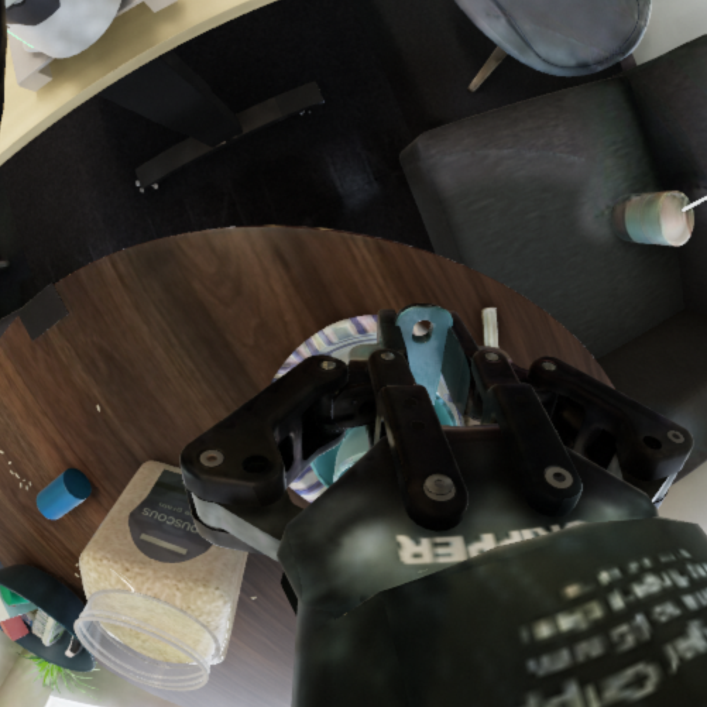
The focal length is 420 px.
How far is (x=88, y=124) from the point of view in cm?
111.4

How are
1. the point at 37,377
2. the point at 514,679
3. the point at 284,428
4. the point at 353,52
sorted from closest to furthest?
1. the point at 514,679
2. the point at 284,428
3. the point at 37,377
4. the point at 353,52

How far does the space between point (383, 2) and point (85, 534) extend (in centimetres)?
156.3

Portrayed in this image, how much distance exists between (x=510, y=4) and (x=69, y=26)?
948 mm

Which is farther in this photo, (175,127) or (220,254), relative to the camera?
(175,127)

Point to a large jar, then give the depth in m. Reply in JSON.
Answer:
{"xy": [172, 620], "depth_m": 0.192}

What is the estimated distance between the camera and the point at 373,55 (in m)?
1.11

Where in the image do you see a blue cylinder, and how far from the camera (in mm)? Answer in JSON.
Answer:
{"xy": [65, 490], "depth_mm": 287}

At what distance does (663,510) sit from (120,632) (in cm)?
135.6

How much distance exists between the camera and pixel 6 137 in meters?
0.42

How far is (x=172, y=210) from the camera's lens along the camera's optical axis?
1240mm

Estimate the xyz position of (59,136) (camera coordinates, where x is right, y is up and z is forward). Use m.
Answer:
(-1.084, 0.749, 1.116)

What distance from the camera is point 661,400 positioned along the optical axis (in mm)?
779

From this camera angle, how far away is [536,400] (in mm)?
100

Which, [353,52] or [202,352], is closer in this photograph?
[202,352]

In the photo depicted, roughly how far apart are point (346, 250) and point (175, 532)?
218 mm

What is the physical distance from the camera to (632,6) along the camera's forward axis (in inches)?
26.89

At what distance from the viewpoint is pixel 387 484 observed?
84 mm

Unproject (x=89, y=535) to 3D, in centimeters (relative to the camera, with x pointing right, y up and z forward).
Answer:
(-26.2, -19.5, 34.2)
